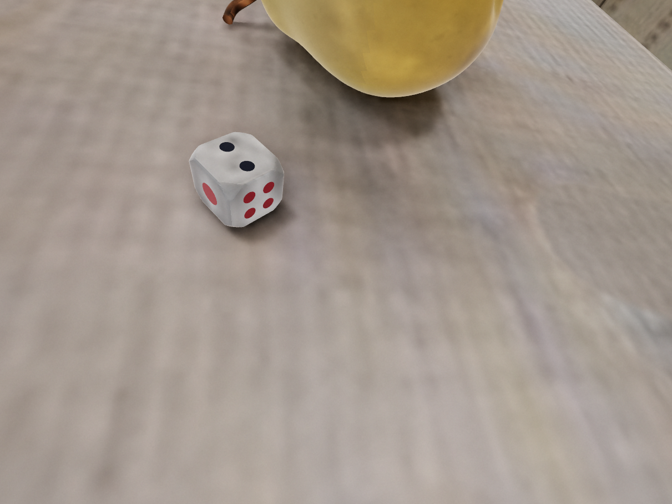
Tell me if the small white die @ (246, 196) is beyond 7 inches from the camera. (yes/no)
no
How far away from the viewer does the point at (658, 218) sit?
4.8 inches
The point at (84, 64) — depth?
4.3 inches
